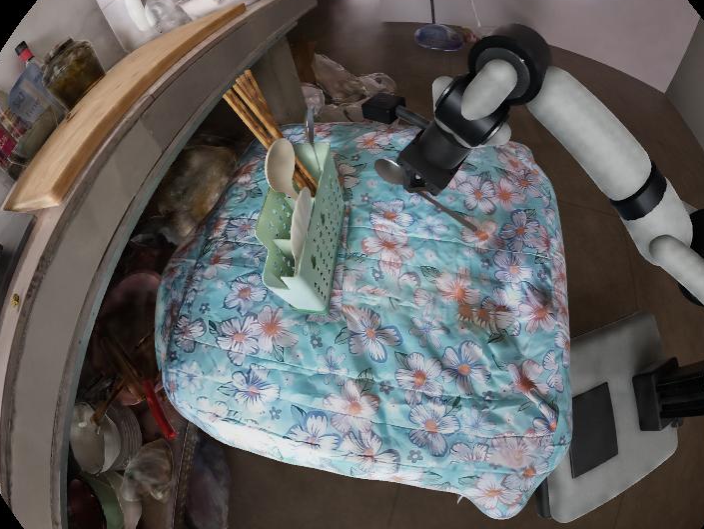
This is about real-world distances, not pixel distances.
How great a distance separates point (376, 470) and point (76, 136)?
1.865ft

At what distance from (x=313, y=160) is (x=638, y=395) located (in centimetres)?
89.7

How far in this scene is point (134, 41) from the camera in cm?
44.5

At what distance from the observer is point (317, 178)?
1.398 feet

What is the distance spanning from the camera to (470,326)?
0.38 meters

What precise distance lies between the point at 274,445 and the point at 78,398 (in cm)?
49.3

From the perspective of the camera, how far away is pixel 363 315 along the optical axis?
402 millimetres

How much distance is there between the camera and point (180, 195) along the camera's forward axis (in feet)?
1.75

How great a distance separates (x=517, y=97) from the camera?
18.0cm

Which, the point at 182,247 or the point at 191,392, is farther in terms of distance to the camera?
the point at 182,247

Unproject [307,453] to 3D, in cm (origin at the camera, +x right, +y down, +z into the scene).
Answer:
(-6.4, 25.8, 34.0)

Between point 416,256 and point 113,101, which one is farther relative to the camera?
point 416,256

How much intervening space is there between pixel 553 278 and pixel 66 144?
704 millimetres

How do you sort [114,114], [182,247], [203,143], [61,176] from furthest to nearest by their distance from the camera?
[203,143] → [182,247] → [114,114] → [61,176]

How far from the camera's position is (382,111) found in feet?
1.01

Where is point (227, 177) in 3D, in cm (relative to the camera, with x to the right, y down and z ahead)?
(-28.3, -19.7, 60.2)

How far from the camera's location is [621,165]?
0.15 metres
